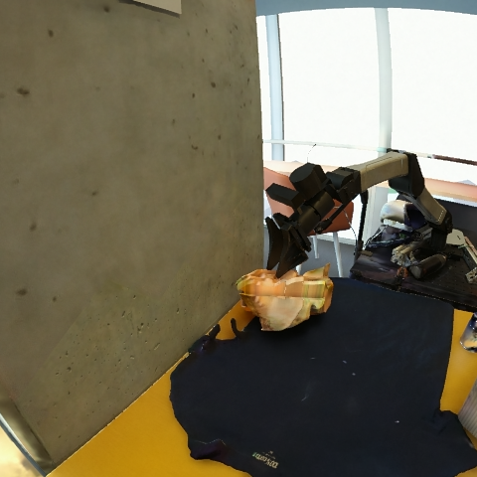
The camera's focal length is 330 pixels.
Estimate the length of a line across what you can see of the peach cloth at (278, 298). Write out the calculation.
True span ≈ 19.9 cm
Endpoints: (240, 302), (331, 293)
Span in the image = √((331 - 240)² + (302 - 293)²) = 91 px
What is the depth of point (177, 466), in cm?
39.5
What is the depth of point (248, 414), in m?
0.476
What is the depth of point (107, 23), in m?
0.349
